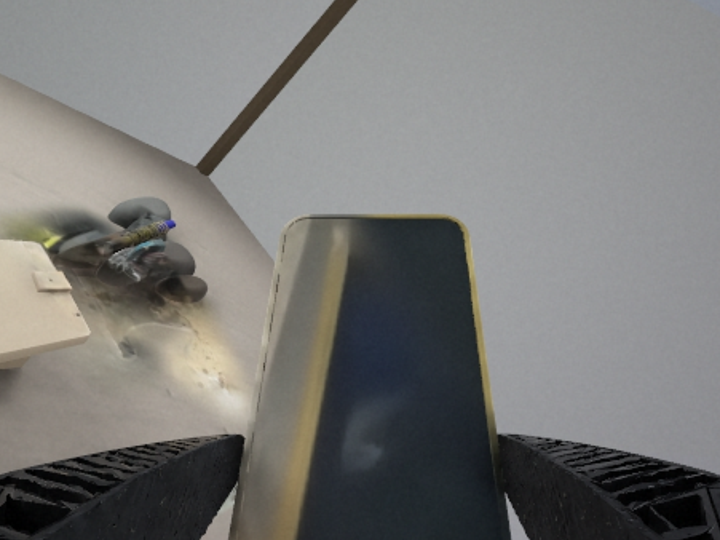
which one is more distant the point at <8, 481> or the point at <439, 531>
point at <439, 531>
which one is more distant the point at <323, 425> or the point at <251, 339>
point at <251, 339>
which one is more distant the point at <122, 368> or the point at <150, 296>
point at <150, 296>
